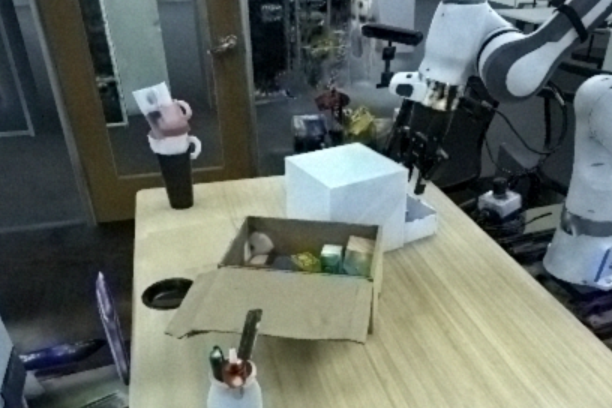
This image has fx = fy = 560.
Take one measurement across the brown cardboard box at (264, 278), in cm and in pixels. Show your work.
Actual size ≈ 27.9 cm
Edges: (196, 277), (382, 282)
Size in the image = √((382 − 196)² + (282 − 277)²) = 186 px
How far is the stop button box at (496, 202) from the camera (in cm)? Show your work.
Actual size ≈ 9.2 cm
Edges: (486, 192), (512, 218)
Size in the image = √((512 − 486)² + (218 − 192)²) = 37 px
Distance = focal length × actual size ÷ size in the image = 560 × 9.2 ÷ 37 = 139.2 cm
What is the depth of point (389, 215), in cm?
102.8
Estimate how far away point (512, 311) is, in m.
0.919
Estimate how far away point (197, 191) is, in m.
1.299
